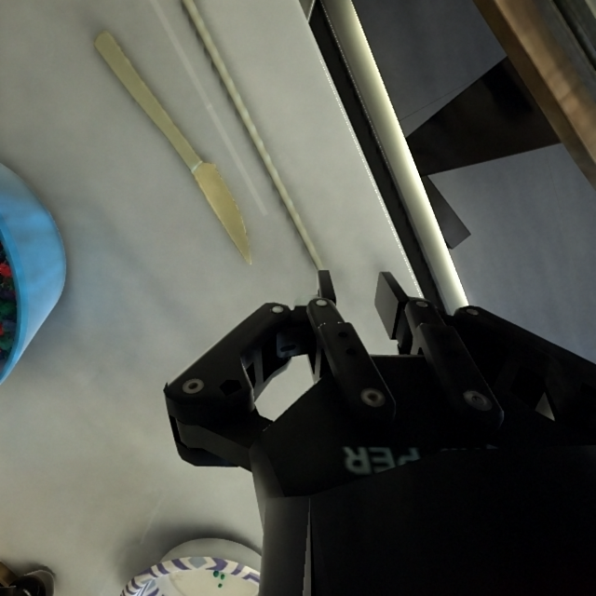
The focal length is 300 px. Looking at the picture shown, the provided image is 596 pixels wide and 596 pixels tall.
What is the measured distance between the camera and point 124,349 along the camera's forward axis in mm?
225

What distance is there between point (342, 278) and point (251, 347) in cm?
11.8

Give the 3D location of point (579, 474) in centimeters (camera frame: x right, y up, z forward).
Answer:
(3.6, -2.2, 3.8)

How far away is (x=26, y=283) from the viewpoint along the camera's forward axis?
0.146m

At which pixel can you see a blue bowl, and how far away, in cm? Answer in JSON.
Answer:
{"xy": [31, 223], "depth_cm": 16.3}

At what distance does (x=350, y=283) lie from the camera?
20.5 cm

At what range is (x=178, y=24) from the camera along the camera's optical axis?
0.165 meters

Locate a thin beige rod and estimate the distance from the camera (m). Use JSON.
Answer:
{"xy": [239, 103], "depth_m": 0.170}

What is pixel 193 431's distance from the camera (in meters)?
0.081

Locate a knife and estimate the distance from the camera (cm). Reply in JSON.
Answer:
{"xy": [126, 74], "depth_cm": 16.9}

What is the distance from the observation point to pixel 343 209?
191 millimetres

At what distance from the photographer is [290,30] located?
164mm

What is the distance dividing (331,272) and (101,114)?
0.169 m

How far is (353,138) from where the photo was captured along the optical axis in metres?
0.179

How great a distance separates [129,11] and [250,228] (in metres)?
0.130

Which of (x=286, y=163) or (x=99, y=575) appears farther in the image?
(x=99, y=575)

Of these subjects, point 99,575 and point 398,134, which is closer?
point 398,134

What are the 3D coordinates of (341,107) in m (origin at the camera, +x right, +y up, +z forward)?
(0.025, 0.111, 0.174)

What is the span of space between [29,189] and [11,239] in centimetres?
7.0

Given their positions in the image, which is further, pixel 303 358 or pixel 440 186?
pixel 440 186
